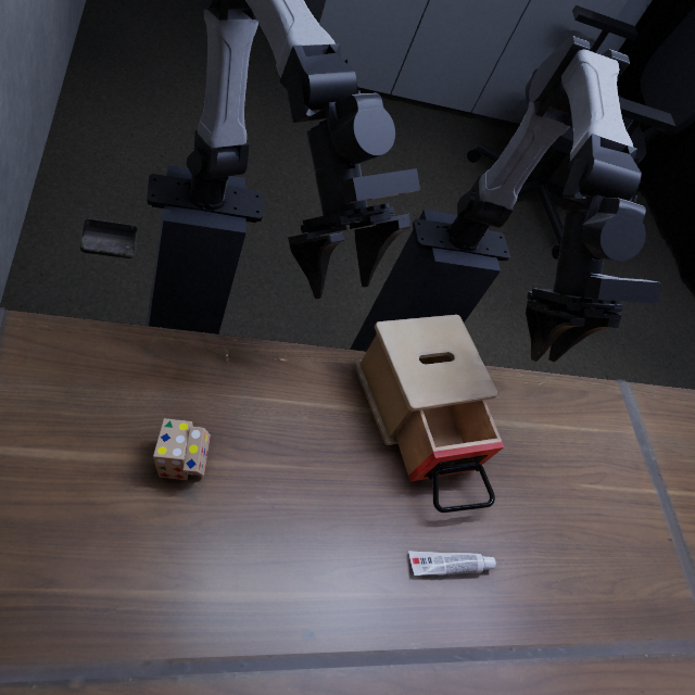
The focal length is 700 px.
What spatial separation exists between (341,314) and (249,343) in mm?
1276

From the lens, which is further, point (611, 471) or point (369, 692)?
point (611, 471)

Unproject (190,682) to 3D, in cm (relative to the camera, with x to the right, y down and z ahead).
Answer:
(-17.6, 37.6, 78.6)

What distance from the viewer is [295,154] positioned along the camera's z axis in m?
2.759

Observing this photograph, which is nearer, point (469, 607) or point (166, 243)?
point (469, 607)

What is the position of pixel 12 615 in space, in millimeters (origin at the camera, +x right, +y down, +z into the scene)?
(-369, 295, 772)

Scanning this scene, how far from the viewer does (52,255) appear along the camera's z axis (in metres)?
2.130

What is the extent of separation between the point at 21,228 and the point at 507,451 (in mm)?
1708

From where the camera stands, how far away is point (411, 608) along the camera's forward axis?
914mm

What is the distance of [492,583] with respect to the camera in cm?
97.0

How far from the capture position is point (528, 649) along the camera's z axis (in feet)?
3.050

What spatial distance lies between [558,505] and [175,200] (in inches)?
31.69

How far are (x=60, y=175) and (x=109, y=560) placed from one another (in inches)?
72.07

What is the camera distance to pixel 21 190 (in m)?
2.085

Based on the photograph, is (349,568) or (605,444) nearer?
(349,568)

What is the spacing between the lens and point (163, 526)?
2.882 feet

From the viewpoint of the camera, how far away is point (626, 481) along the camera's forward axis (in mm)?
1150
